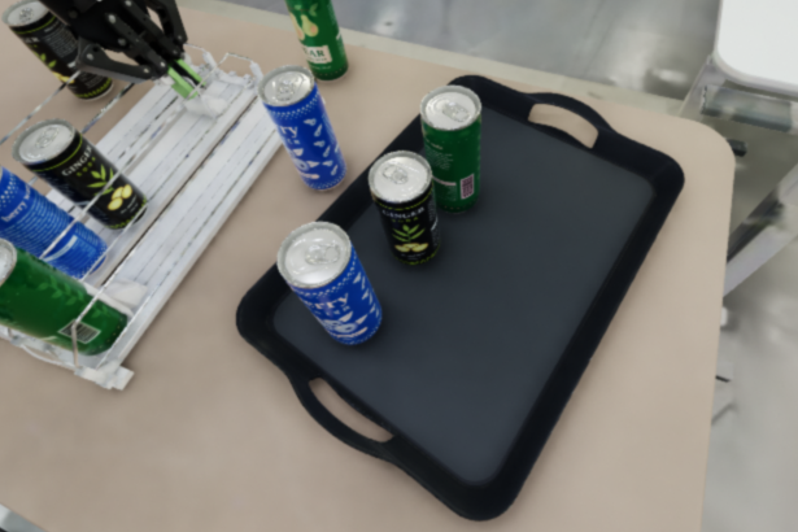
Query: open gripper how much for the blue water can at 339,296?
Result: 5.0 cm
